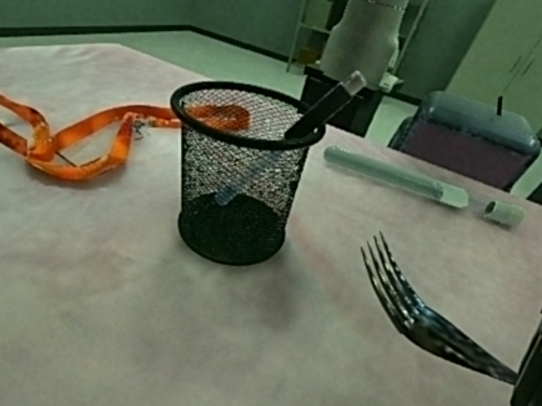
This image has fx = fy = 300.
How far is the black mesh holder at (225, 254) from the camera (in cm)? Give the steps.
Physical span ≈ 12.7 cm
Edge pixels: (247, 83), (247, 265)
Span in the image = 265 - 83 = 182 px
Depth = focal length × physical span / span in the image = 300 × 12.7 / 182 = 20.9 cm
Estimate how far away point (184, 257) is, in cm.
20.4
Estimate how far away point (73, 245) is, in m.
0.196
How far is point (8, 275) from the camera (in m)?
0.171
